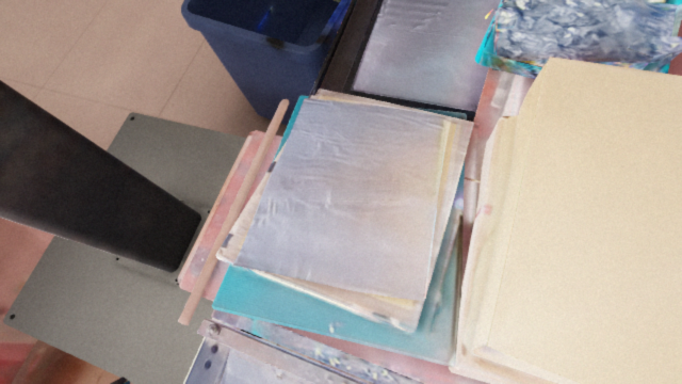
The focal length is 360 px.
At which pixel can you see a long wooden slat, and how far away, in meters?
(203, 276), 0.450 meters

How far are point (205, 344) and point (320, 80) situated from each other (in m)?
0.399

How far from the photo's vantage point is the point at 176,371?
71.1 cm

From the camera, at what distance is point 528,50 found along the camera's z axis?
481 millimetres

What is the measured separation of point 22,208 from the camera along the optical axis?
0.459 metres

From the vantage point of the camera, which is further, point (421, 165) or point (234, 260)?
point (421, 165)

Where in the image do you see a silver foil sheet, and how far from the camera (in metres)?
(327, 218), 0.403 metres

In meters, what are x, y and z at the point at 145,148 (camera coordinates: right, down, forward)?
(-0.502, -0.111, 0.937)

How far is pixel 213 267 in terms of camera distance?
0.456 meters

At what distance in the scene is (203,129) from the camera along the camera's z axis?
933 millimetres

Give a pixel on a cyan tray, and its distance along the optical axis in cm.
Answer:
(486, 57), 48.2 cm

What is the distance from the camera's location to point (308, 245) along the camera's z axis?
15.19 inches

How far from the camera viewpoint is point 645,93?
29.9 centimetres

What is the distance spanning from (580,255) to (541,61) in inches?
12.26

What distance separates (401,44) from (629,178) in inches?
15.49

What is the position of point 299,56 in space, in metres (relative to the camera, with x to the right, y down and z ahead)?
(-0.090, -0.299, 0.803)

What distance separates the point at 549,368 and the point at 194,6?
102.3 centimetres

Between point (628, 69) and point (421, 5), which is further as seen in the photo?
point (421, 5)

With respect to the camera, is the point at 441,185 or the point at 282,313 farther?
the point at 441,185

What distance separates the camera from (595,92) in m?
0.305
